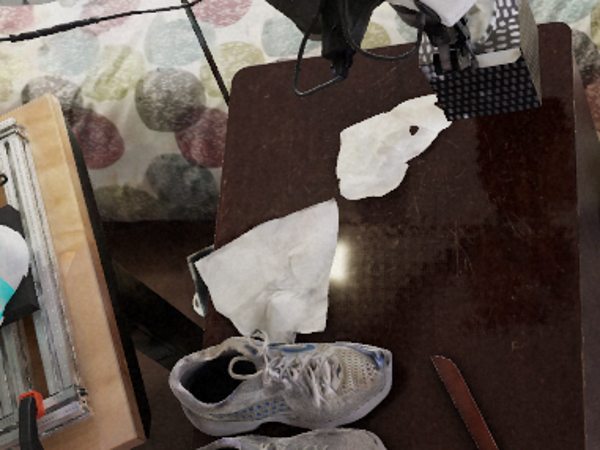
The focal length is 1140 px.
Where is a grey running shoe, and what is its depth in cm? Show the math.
Pixel: (298, 386)
Endpoints: (170, 386), (391, 371)
Apparent span = √((391 - 170)² + (386 - 371)²) = 222 px
Physical span ≈ 25.6 cm
Distance = focal length × physical span / apparent span = 1140 × 25.6 / 222 = 131.5 cm
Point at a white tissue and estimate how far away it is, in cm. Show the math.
Pixel: (246, 269)
Endpoints: (215, 309), (333, 259)
Apparent span = √((333 - 215)² + (309 - 259)²) = 128 px
Physical span ≈ 16.6 cm
Distance = focal length × physical span / apparent span = 1140 × 16.6 / 128 = 147.8 cm
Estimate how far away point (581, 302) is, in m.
1.369
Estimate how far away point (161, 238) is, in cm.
251.7
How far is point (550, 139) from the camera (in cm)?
142.0
